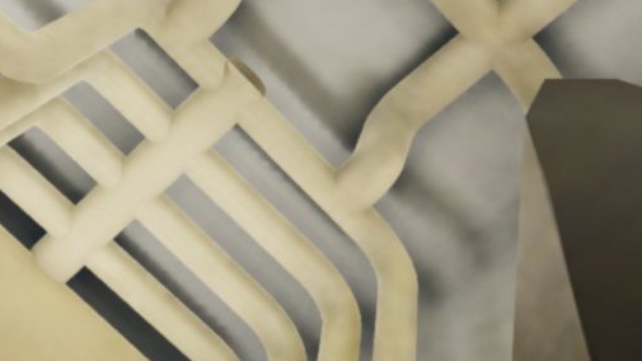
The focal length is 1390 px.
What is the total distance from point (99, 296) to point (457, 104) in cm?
5.3

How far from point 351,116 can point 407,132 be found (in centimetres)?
1.1

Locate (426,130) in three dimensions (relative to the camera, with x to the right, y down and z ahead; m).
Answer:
(0.013, -0.006, 0.165)

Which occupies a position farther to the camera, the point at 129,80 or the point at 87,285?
the point at 87,285

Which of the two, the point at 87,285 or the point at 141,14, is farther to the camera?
the point at 87,285

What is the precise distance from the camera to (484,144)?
6.50 inches

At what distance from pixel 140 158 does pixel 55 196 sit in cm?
1.2

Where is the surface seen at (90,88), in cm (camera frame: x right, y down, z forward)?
(-2.7, -1.1, 16.8)

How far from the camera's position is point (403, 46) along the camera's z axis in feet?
0.53

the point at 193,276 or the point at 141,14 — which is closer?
the point at 141,14

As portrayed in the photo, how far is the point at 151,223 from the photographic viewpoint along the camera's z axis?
0.506ft

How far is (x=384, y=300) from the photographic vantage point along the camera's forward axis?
0.476 ft

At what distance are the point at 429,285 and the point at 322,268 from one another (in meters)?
0.02

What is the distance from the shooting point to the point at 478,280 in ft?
0.55

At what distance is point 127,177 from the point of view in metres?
0.15

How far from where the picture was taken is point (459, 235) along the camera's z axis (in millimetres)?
171

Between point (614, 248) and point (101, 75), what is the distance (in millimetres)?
97

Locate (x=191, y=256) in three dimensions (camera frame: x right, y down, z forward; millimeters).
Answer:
(-14, 8, 156)

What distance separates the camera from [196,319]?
162mm

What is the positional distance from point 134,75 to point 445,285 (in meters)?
0.05

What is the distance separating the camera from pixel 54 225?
0.511ft
